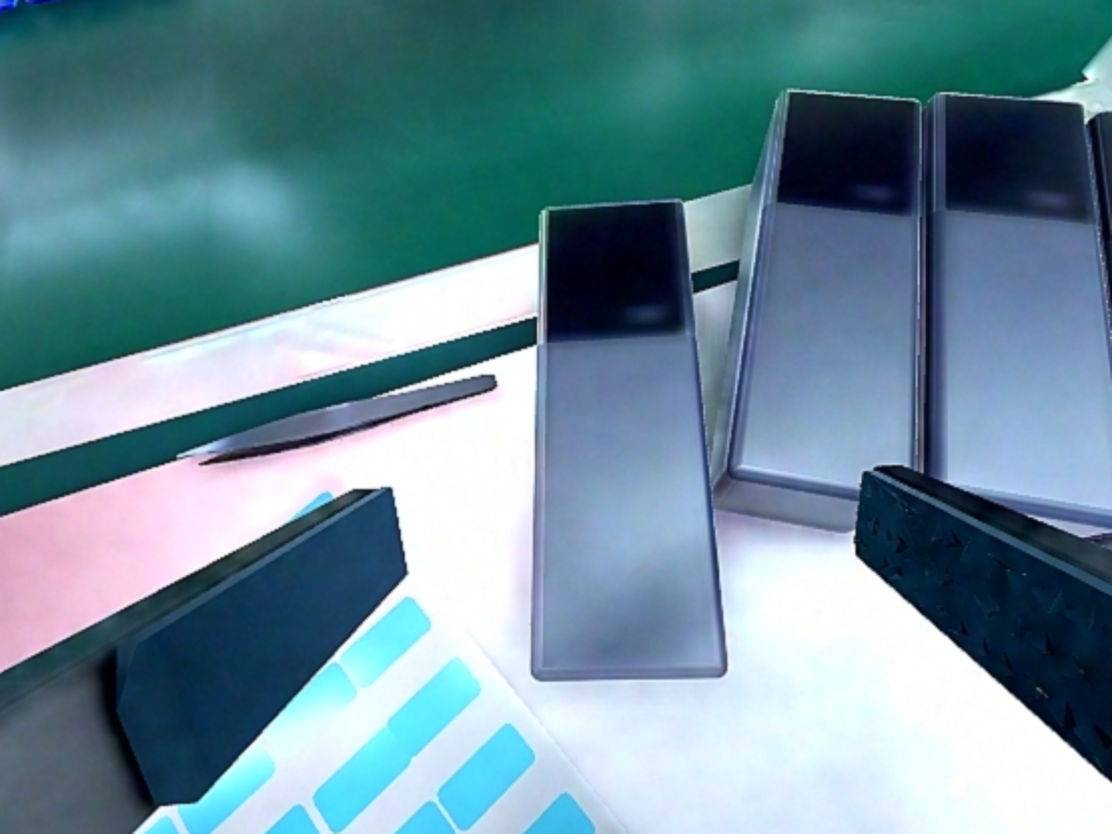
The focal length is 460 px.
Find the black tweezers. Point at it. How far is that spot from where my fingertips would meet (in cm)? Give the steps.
Where the fingertips would meet: pixel (622, 523), depth ≈ 9.5 cm
Black tweezers: pixel (389, 409), depth ≈ 18.8 cm
Forward = object depth - fingertip depth = 18.8 - 9.5 = 9.3 cm
Right of the fingertips ≈ -9.2 cm
Down from the fingertips ≈ -3.7 cm
Total distance = √(forward² + right² + down²) = √(9.3² + (-9.2)² + (-3.7)²) = 13.6 cm
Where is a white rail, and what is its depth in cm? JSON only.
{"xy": [223, 371], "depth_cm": 20.9}
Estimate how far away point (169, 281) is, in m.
0.241
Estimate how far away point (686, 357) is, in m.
0.147
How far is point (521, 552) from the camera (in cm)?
17.5
